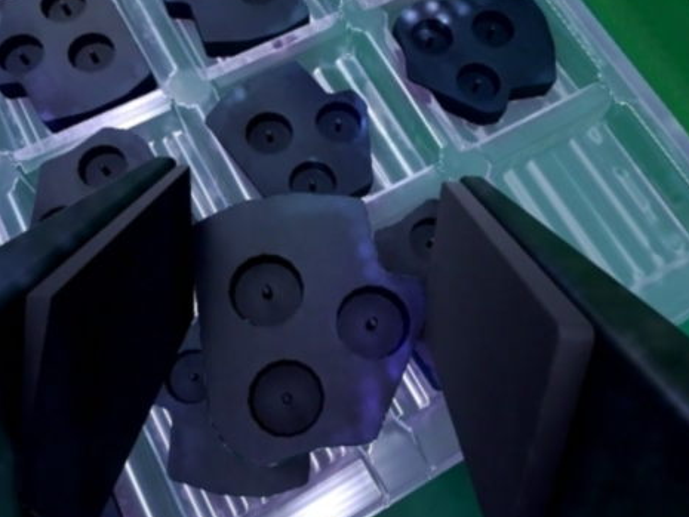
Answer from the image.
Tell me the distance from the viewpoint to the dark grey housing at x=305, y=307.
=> Approx. 9.9 centimeters
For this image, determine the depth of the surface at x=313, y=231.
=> Approx. 10.3 centimeters
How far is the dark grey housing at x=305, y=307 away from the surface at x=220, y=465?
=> Approx. 5.5 centimeters
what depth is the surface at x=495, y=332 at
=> Approx. 6.2 centimeters
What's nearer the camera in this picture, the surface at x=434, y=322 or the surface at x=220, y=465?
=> The surface at x=434, y=322
